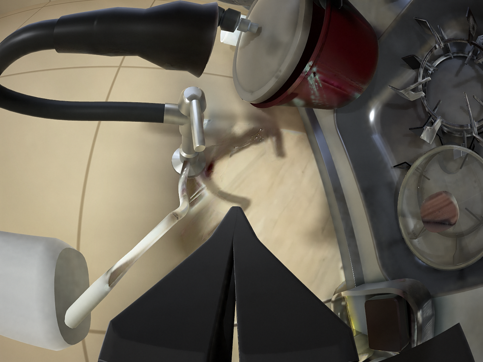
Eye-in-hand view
what's the side-to-side gap from the fingers to the metal stove grate at (427, 135)
In meters, please. Reply in plain English. Maybe 0.266 m to the right.
For alignment with the tap at (180, 22), would you move the gripper left or right? Reply in plain English. The tap at (180, 22)? left.
How far in the gripper's pointing direction does the tap at (180, 22) lie beyond the fingertips, in meters? Reply in plain English. The tap at (180, 22) is 0.047 m ahead.
how far forward along the gripper's axis is the tap lever at (195, 114) relative to the finger tips
In meters, please. Reply in plain English. Approx. 0.110 m.
